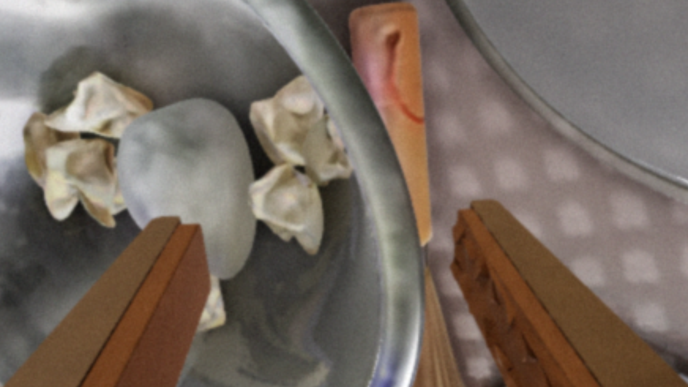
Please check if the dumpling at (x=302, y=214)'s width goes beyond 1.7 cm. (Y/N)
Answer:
Y
